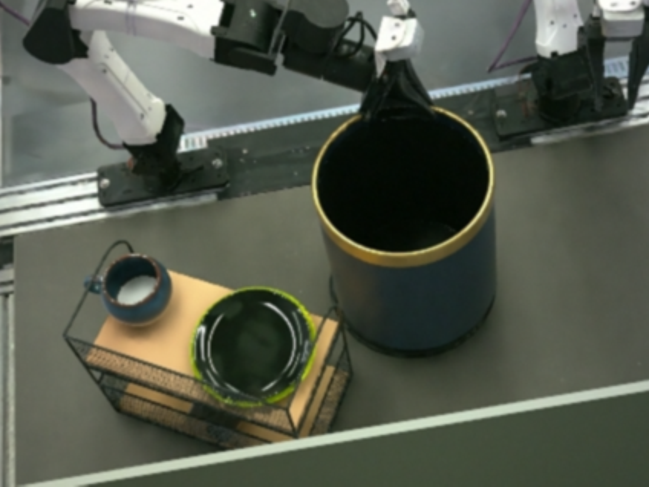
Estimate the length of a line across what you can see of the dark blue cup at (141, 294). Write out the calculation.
Real size ~ 9.3 cm
Endpoints: (111, 262), (161, 316)
Apparent size = sqrt((161 - 111)**2 + (316 - 262)**2) = 74 px
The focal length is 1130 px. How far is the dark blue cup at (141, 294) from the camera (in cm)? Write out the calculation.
Depth = focal length * real size / apparent size = 1130 * 9.3 / 74 = 142.0 cm
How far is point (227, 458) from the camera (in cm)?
55.6
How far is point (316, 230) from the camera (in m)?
1.69
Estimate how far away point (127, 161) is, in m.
1.75
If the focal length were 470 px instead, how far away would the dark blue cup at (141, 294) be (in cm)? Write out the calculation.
Depth = focal length * real size / apparent size = 470 * 9.3 / 74 = 59.1 cm
